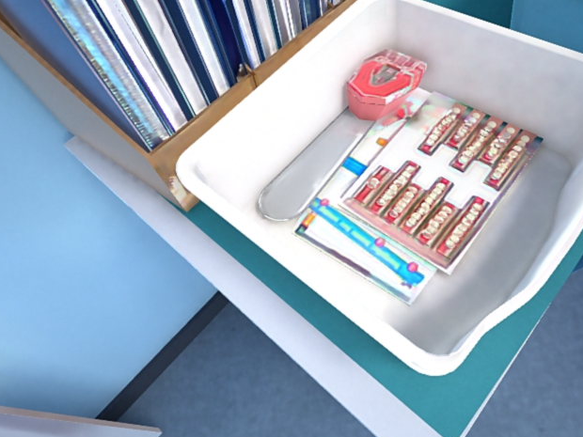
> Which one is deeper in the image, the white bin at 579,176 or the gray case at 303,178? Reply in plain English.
Of the gray case at 303,178 and the white bin at 579,176, the more remote from the camera is the gray case.
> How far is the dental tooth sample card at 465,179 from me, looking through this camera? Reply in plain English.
The z-distance from the camera to the dental tooth sample card at 465,179 is 428 millimeters.
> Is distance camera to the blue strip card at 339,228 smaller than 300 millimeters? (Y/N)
N
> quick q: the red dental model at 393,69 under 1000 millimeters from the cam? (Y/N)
Y
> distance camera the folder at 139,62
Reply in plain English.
Relative to the camera, the folder at 139,62 sits at a depth of 342 millimeters.
